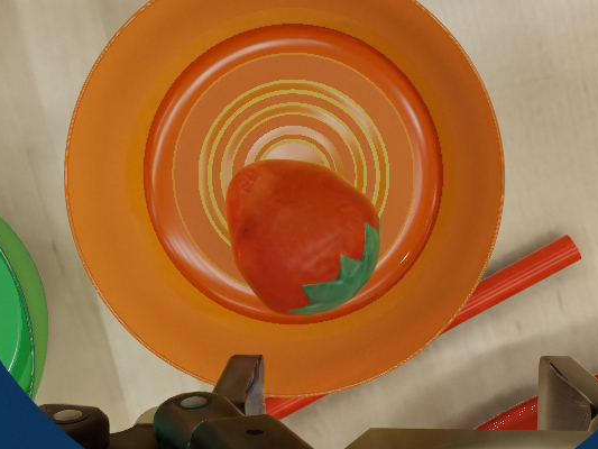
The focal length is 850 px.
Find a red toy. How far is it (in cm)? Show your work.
Position in the image: (333, 247)
Opposite edges: (302, 160), (302, 316)
Apparent size = 316 - 160 = 156 px
True size ≈ 4.5 cm
Depth = focal length × true size / apparent size = 850 × 4.5 / 156 = 24.5 cm
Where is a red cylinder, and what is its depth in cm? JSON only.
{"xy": [531, 265], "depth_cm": 27.3}
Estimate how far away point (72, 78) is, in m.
0.277
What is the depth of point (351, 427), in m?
0.289
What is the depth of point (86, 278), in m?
0.284
